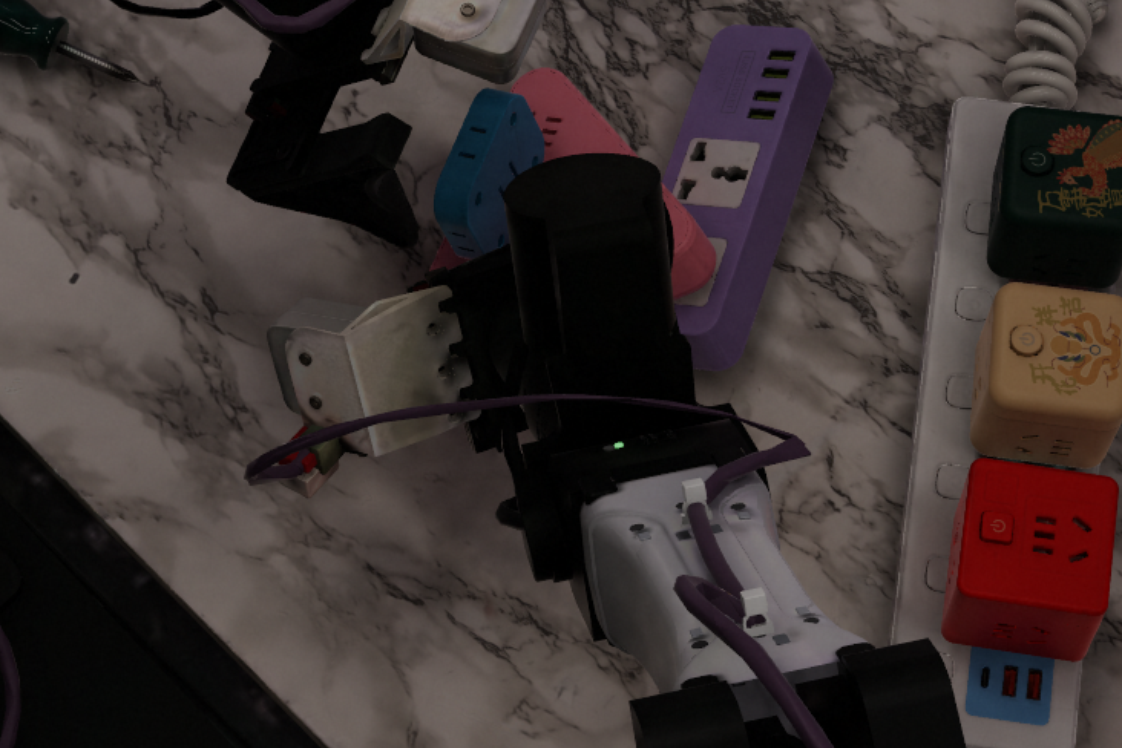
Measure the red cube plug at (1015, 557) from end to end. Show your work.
Physical size ≈ 6.8 cm
Opposite edges: (950, 548), (1110, 571)
Apparent size = √((1110 − 950)² + (571 − 548)²) = 162 px
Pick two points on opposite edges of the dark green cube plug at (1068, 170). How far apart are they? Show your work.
Physical size ≈ 7.6 cm
Opposite edges: (1056, 283), (1075, 110)
Apparent size = √((1075 − 1056)² + (283 − 110)²) = 174 px
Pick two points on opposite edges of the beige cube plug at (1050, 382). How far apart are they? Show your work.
Physical size ≈ 7.6 cm
Opposite edges: (1041, 462), (1063, 288)
Apparent size = √((1063 − 1041)² + (462 − 288)²) = 175 px
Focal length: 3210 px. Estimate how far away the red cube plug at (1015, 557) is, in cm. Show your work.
Distance = focal length × physical size / apparent size = 3210 × 6.8 / 162 = 134.7 cm
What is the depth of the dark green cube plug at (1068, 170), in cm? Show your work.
Distance = focal length × physical size / apparent size = 3210 × 7.6 / 174 = 140.2 cm
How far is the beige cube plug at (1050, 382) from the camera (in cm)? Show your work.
Distance = focal length × physical size / apparent size = 3210 × 7.6 / 175 = 139.4 cm
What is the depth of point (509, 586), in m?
1.37
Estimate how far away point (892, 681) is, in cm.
91.9
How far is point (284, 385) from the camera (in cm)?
128.6
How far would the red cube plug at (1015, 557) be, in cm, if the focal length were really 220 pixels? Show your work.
Distance = focal length × physical size / apparent size = 220 × 6.8 / 162 = 9.2 cm
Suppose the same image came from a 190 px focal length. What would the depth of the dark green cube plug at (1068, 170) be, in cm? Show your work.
Distance = focal length × physical size / apparent size = 190 × 7.6 / 174 = 8.3 cm
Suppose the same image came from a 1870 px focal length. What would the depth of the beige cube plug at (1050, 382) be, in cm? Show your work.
Distance = focal length × physical size / apparent size = 1870 × 7.6 / 175 = 81.2 cm
